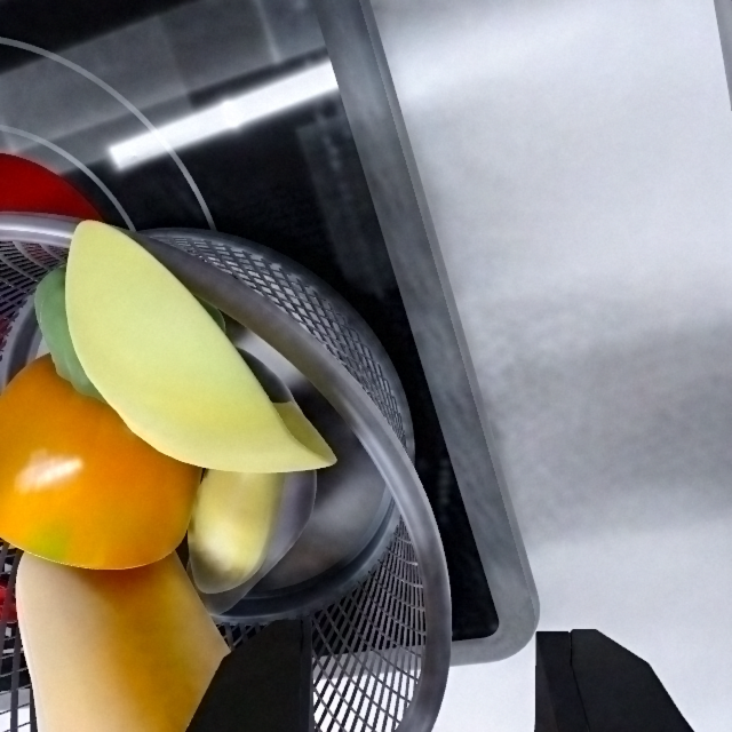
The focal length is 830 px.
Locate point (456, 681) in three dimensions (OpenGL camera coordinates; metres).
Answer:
(0.020, -0.069, -0.183)

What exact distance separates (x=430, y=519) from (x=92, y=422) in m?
0.059

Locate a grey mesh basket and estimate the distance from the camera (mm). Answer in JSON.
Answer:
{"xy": [273, 324], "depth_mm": 96}

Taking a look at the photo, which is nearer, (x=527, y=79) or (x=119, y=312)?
(x=119, y=312)

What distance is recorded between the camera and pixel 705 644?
0.166 meters

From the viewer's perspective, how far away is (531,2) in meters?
0.128

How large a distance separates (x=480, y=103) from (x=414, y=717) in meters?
0.095

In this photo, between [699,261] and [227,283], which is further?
[699,261]

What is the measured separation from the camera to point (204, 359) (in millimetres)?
69

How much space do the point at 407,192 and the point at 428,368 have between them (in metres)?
0.032

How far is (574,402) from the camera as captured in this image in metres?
0.152

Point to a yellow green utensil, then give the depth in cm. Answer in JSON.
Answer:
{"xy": [261, 432], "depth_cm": 7.6}

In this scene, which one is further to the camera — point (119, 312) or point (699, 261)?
point (699, 261)

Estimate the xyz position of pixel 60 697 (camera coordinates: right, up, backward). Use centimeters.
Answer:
(-4.7, -5.1, -12.7)

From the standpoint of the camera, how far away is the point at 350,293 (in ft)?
0.487

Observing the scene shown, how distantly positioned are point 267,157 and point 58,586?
0.082m

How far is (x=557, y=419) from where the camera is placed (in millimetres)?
154

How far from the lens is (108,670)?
0.418 ft

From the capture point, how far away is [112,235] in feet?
0.231
